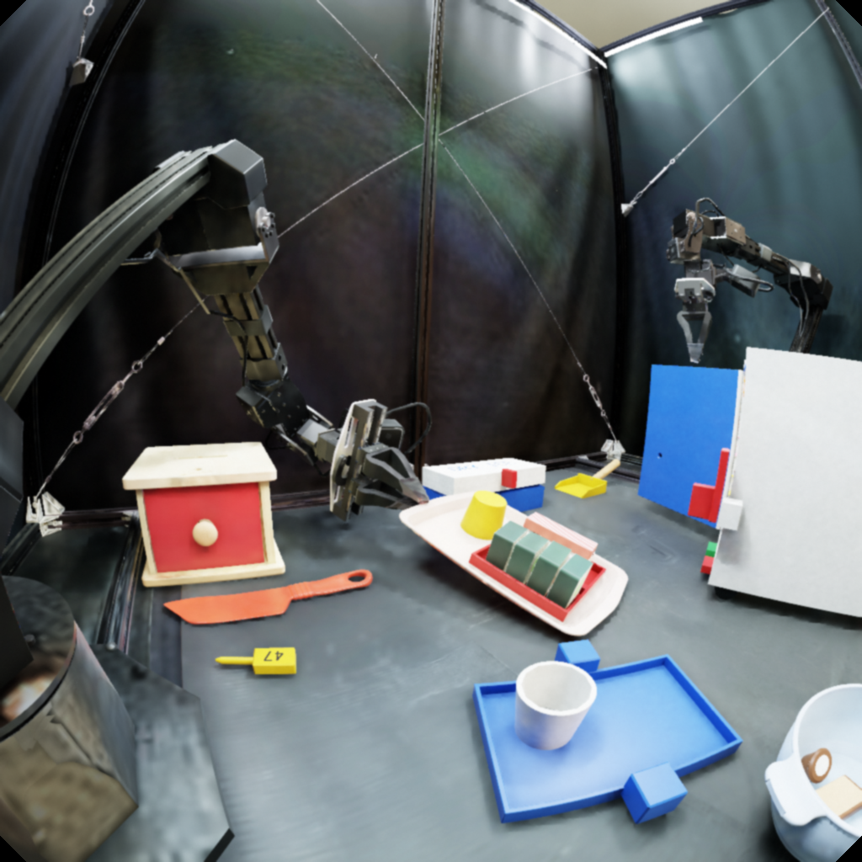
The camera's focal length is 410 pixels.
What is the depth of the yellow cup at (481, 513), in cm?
43.2
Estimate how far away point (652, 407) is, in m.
0.576
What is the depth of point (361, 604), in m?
0.336
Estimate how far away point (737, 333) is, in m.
0.734
